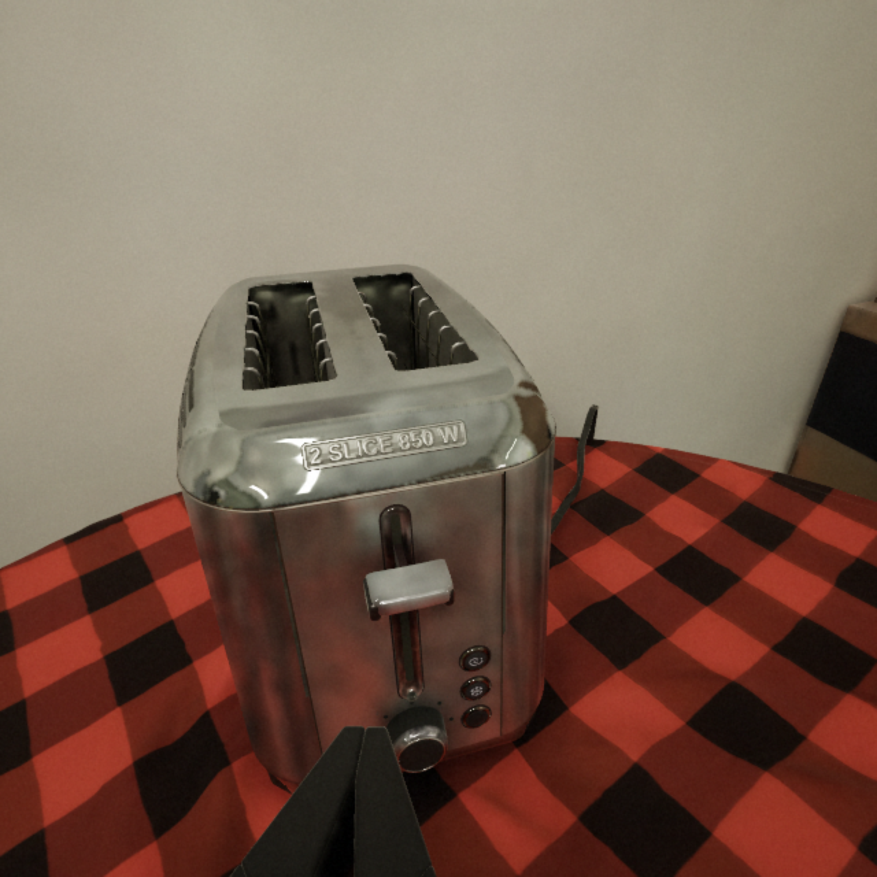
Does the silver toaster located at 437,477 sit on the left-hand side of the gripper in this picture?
no
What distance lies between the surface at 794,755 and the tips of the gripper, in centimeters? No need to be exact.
I'd put it at 27 cm.
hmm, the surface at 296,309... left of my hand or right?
Left, as far as I can tell.
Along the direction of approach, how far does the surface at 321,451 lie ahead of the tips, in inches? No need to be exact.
The surface at 321,451: 3 in.
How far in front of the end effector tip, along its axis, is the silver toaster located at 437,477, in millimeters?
About 97 mm, forward only.
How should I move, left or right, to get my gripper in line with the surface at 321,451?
Left, I think.
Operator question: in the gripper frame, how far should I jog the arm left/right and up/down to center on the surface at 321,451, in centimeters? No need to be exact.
It's 2 cm left and 3 cm up.
